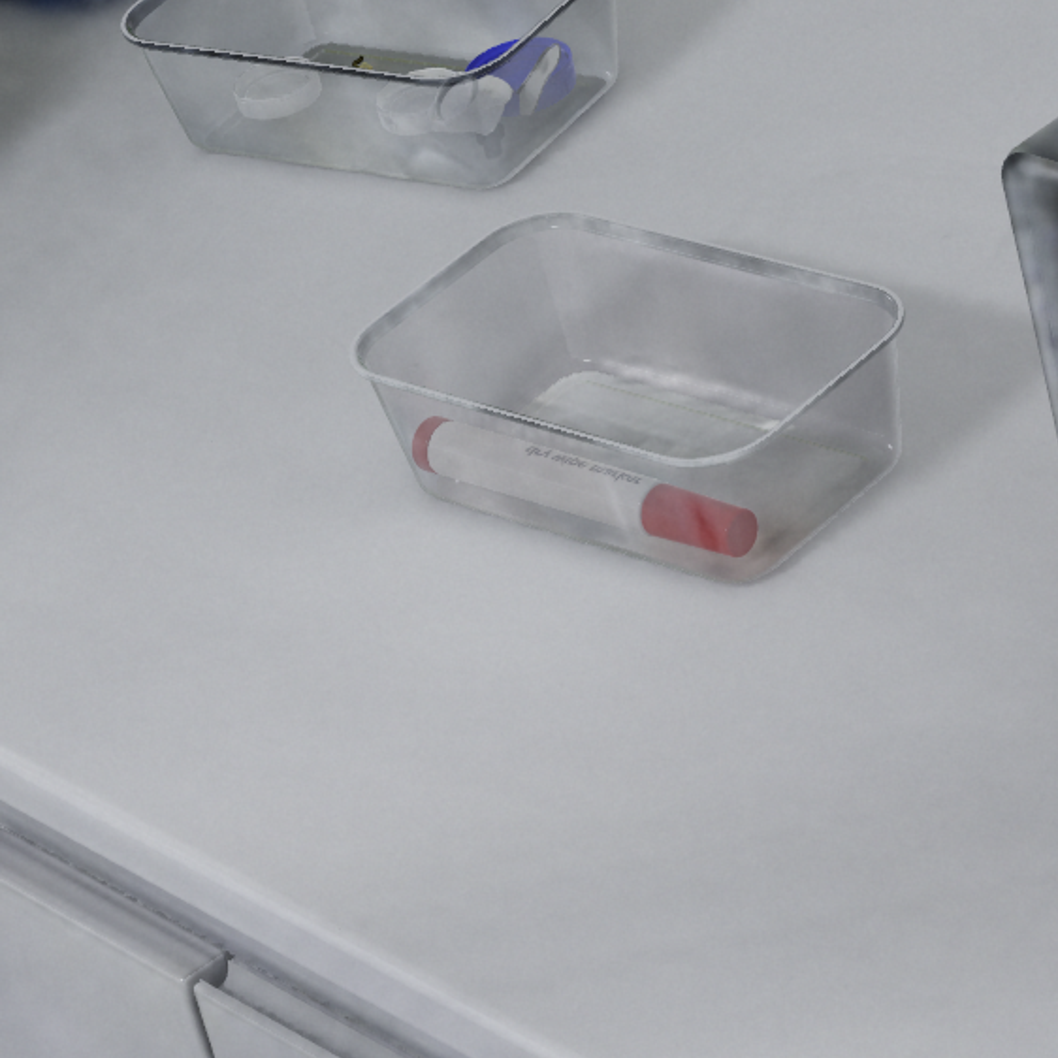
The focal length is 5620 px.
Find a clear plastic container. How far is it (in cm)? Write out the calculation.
Position in the image: (592, 388)
Opposite edges: (366, 325), (897, 458)
Apparent span = √((897 − 366)² + (458 − 325)²) = 547 px
Physical span ≈ 18.1 cm
Depth = focal length × physical span ÷ apparent span = 5620 × 18.1 ÷ 547 = 186.0 cm
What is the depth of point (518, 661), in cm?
170.9
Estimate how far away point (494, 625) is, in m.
1.729
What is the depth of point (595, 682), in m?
1.691
